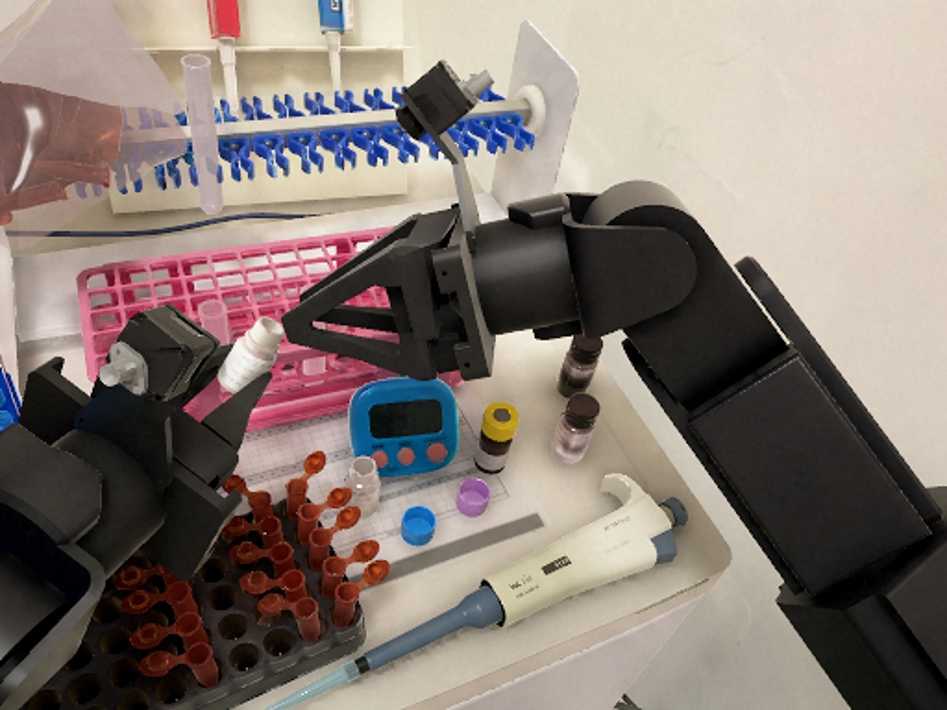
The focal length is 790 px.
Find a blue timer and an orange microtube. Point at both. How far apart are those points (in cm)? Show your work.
Blue timer: pixel (413, 442), depth ≈ 51.0 cm
Orange microtube: pixel (282, 555), depth ≈ 43.2 cm
Difference in the image plane ≈ 8.5 cm
Depth difference = 51.0 - 43.2 = 7.8 cm
Straight-line distance = sqrt(difference in the image plane^2 + depth difference^2) = sqrt(8.5^2 + 7.8^2) = 11.5 cm
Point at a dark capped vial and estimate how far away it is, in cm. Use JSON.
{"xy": [570, 370], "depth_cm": 56.9}
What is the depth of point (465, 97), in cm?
35.1
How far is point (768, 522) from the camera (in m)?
0.373
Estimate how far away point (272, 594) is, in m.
0.406
